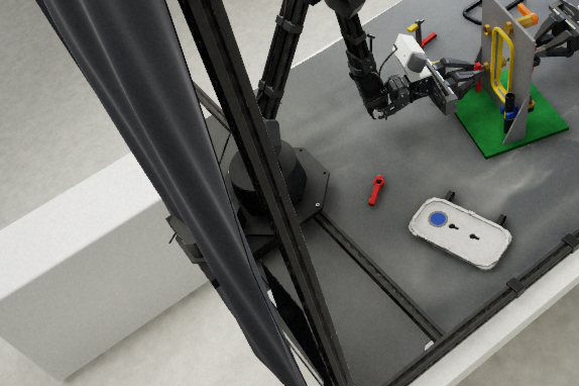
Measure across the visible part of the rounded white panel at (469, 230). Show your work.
Real size ≈ 16.5 cm
Edge pixels: (421, 205), (506, 249)
Size in pixels = √((506 - 421)² + (249 - 205)²) = 96 px
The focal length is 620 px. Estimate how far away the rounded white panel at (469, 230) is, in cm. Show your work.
Distance from the camera = focal length × real size / size in pixels = 620 × 16.5 / 96 = 106.6 cm
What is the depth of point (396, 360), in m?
0.95
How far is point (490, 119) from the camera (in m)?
1.21
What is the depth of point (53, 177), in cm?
244.4
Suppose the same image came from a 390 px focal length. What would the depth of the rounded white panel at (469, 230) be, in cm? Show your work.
Distance from the camera = focal length × real size / size in pixels = 390 × 16.5 / 96 = 67.0 cm
